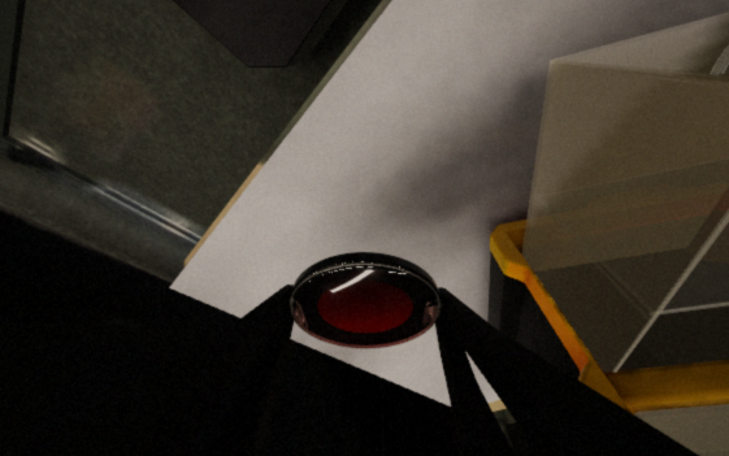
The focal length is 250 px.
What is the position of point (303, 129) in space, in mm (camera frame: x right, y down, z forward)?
(-37, -61, 150)

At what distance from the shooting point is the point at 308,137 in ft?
0.50

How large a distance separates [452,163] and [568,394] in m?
0.14

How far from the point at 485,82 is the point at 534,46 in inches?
1.05

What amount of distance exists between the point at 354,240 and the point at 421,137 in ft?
0.32

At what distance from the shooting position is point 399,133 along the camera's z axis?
0.492 feet

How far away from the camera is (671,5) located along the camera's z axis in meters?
0.11

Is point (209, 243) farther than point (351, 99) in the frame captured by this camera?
Yes

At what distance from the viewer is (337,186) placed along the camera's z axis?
0.17 metres

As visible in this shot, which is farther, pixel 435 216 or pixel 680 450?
pixel 435 216

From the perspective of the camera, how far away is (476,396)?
0.09m

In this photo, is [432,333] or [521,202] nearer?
[521,202]

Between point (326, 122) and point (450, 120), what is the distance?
7.4 centimetres

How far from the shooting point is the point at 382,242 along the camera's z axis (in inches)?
8.12

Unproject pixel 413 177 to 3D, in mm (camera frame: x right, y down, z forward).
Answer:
(35, -36, 168)

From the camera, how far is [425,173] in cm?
16.6

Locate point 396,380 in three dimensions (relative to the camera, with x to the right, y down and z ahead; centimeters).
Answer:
(4.9, 22.0, 37.4)

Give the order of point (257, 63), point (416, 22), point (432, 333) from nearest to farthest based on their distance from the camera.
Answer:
1. point (416, 22)
2. point (432, 333)
3. point (257, 63)

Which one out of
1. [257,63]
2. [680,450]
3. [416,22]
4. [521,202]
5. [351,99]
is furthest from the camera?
[257,63]

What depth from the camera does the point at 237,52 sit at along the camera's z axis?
1.780ft

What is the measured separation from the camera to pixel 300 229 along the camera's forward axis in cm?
19.9

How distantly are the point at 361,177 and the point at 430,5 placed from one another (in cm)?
9.7
